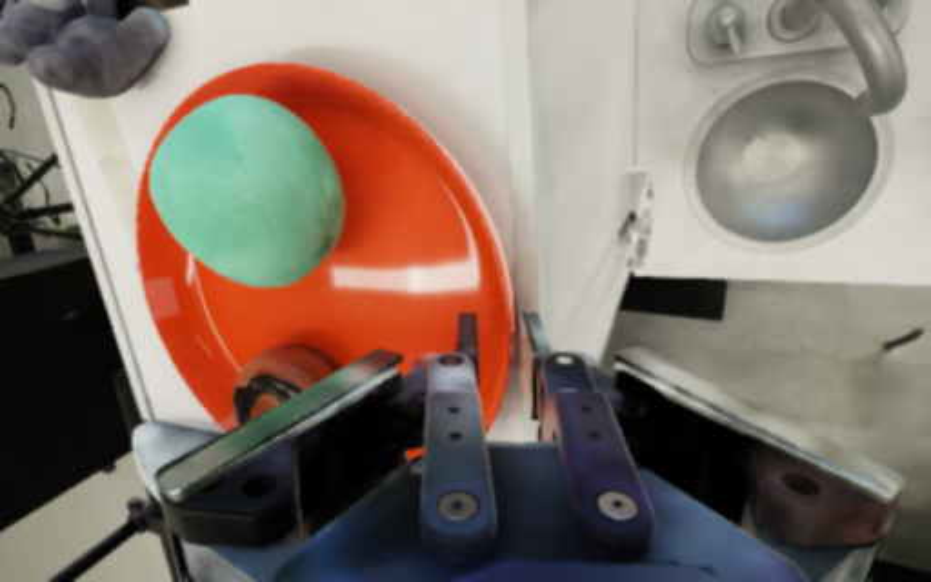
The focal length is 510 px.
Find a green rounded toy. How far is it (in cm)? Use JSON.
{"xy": [228, 191], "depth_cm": 15.2}
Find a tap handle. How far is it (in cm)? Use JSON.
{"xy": [724, 28], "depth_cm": 39.9}
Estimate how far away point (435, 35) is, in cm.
17.1
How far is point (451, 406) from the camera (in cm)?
10.6
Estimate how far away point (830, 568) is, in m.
0.084
